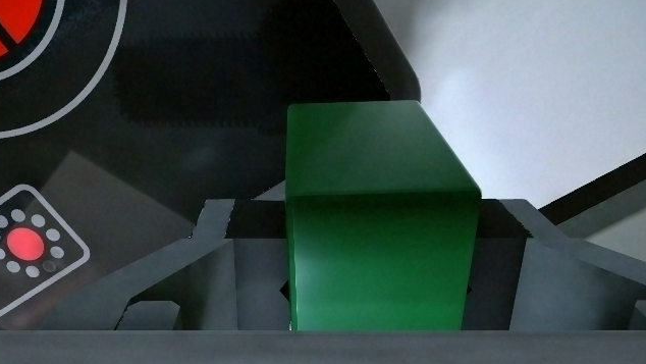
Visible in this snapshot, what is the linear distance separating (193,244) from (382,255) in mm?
26

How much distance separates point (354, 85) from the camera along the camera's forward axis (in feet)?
0.42

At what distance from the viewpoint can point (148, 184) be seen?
13.6 cm

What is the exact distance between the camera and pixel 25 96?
12.6 cm

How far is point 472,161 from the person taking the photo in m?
0.14

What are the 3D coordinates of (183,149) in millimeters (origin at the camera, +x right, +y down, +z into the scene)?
(-38, -9, 133)

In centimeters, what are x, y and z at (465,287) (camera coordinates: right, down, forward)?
(2.0, 1.5, 7.2)

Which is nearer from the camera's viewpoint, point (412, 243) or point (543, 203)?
point (412, 243)

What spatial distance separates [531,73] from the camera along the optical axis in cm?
13.3

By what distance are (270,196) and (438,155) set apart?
0.239 feet

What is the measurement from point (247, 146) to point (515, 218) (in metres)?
0.08

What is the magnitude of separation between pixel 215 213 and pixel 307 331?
4.2 cm

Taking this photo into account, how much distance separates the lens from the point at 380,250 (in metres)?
0.07

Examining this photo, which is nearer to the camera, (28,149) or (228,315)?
(228,315)

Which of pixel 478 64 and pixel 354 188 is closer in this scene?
pixel 354 188

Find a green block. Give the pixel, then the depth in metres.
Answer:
(345,204), 0.064 metres

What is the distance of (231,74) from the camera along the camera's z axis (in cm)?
12.6

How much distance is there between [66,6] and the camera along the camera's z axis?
11.8 centimetres
